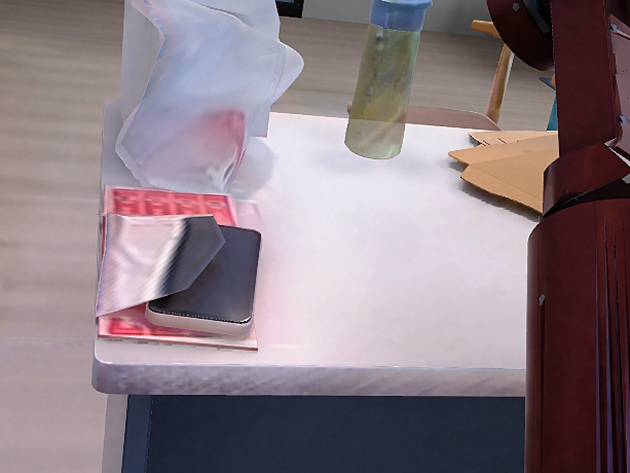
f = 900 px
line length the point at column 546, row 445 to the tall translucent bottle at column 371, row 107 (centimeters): 77.5
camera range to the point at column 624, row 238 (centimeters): 27.0
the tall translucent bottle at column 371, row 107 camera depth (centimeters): 100.4
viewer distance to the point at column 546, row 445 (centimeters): 25.6
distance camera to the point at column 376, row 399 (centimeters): 129.3
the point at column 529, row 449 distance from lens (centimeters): 26.4
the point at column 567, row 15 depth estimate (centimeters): 34.3
